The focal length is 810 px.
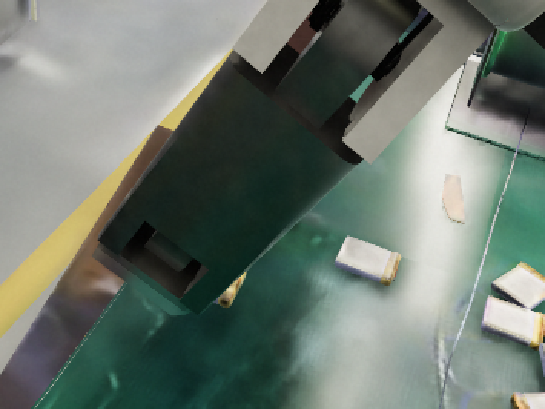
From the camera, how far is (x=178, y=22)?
2.176 metres

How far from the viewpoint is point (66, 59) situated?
192.4 cm

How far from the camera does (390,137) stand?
0.163 meters

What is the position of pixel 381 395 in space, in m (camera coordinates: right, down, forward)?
(0.039, 0.069, 0.285)

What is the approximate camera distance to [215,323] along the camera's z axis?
0.985 ft

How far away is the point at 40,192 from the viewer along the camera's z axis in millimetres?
1521

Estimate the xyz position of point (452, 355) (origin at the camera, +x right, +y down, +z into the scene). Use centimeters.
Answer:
(6.9, 5.8, 30.5)

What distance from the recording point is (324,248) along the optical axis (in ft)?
1.138

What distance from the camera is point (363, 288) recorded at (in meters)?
0.330

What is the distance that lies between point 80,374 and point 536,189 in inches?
10.05

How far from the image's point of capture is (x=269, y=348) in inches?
11.60

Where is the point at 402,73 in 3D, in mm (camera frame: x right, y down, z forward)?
(25, -25, 158)

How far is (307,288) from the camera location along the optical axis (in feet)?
1.065
